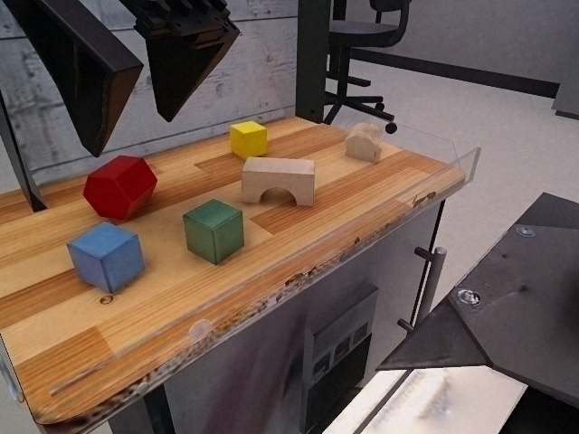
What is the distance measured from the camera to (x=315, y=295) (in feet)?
1.02

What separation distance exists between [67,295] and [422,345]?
204 millimetres

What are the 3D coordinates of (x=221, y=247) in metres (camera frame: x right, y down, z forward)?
(-0.045, 0.020, 0.259)

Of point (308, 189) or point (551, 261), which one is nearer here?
point (551, 261)

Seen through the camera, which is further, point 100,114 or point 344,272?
point 344,272

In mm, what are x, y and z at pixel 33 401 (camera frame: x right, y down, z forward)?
(-117, 84, 179)

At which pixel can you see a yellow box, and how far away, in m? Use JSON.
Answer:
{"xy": [253, 136], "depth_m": 0.401}

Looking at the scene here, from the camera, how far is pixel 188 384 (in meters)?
0.25

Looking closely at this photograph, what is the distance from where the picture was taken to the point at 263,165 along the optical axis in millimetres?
329

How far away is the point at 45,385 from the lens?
186 mm

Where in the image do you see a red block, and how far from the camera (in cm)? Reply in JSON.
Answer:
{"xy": [112, 193], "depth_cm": 29.3}

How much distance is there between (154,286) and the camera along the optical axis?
245 mm

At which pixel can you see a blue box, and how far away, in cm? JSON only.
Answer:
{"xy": [109, 268], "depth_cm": 22.9}

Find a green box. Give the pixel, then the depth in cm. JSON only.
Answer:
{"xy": [206, 233], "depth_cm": 25.1}

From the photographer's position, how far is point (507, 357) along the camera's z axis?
0.474ft

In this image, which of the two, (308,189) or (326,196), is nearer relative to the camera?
(308,189)

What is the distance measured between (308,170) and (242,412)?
0.655 ft

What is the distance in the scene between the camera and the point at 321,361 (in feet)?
1.12

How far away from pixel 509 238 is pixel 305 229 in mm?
141

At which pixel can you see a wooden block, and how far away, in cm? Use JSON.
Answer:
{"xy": [299, 187], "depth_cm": 32.2}

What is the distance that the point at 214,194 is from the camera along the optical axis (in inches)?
13.61

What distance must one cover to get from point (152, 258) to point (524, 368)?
0.22 metres
